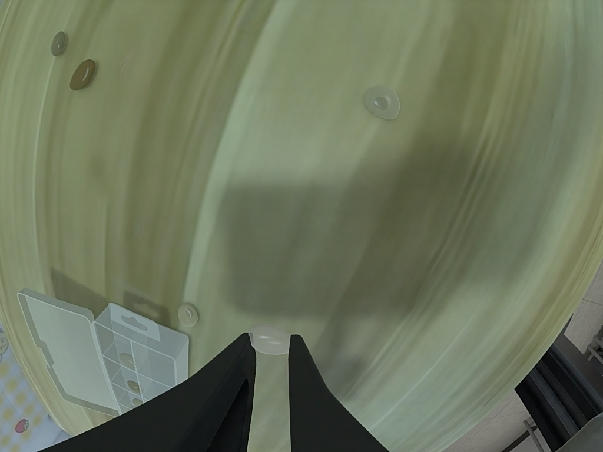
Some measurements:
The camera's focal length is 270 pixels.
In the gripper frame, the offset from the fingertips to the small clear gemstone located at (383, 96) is 4.2 cm right, 8.3 cm up and 4.3 cm forward.
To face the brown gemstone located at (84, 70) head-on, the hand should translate 10.6 cm left and 11.3 cm up.
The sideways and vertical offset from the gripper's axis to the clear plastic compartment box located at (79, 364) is 17.0 cm left and 8.7 cm down.
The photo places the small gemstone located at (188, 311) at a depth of 13.3 cm.
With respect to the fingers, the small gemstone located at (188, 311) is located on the left.
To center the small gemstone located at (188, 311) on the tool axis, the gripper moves 5.3 cm left and 2.4 cm down.
